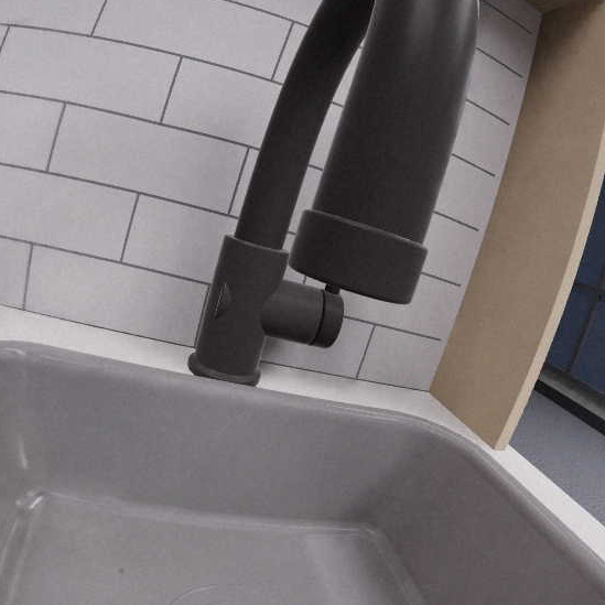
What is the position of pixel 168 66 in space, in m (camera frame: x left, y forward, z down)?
(0.069, 0.193, -0.120)

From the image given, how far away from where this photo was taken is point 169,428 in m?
0.18

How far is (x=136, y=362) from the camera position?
0.19 m

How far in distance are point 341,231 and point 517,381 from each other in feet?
0.58

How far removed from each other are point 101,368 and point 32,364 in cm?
3.1

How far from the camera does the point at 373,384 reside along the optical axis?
0.26 meters

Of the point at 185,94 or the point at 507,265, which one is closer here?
the point at 185,94

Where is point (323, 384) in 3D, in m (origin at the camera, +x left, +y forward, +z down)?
(-0.012, 0.239, 0.045)

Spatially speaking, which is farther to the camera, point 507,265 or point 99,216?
point 507,265

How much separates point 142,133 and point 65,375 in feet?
0.40

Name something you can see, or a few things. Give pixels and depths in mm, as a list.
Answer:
- tap lever [335, 312]: 206 mm

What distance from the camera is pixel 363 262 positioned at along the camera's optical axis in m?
0.07

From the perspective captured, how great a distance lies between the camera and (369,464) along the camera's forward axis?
0.21m

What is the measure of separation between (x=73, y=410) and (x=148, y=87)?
0.16 meters

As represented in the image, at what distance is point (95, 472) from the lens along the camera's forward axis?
171 millimetres

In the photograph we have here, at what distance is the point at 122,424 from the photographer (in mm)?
171

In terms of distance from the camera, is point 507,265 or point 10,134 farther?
point 507,265

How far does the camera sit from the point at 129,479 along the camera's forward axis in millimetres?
176
